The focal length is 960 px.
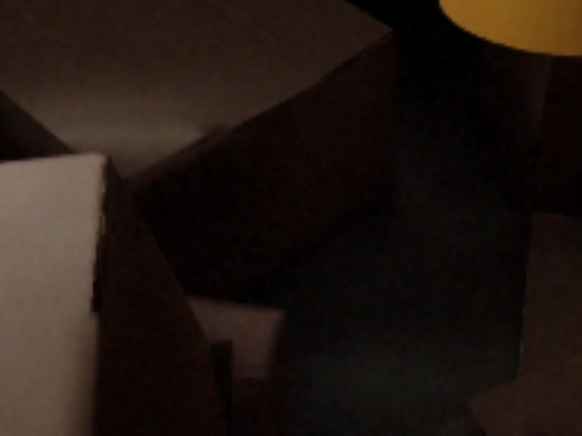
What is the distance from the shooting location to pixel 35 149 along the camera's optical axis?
53.2 cm

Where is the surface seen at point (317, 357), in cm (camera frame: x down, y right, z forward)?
(7.8, 1.6, 55.3)

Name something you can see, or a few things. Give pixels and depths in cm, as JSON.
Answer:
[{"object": "cardboard box", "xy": [227, 26], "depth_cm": 55.9}]

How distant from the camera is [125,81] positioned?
20.66 inches

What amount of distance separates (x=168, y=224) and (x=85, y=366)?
10.14 inches

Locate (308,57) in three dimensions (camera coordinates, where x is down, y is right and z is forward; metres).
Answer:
(-0.090, 0.010, 0.538)

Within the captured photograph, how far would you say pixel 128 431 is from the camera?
26.7 centimetres

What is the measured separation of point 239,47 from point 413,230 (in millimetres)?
166

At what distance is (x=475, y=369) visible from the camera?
542 millimetres

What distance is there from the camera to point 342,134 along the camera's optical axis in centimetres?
56.7

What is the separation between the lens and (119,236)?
301 millimetres

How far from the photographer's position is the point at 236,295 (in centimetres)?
58.7

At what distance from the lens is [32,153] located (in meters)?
0.540
